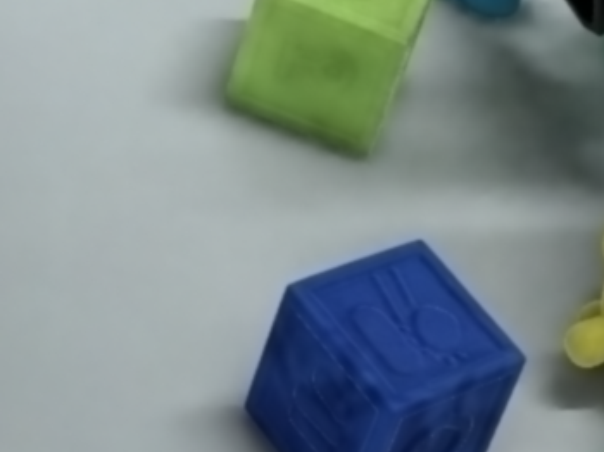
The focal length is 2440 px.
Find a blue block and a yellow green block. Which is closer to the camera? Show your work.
Blue block: at (409, 354), depth: about 70.4 cm
Yellow green block: at (349, 47), depth: about 82.7 cm
Comparison: 70.4 < 82.7
Answer: blue block
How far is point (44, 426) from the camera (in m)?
0.710
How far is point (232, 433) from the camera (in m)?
0.732
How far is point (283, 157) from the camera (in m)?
0.838
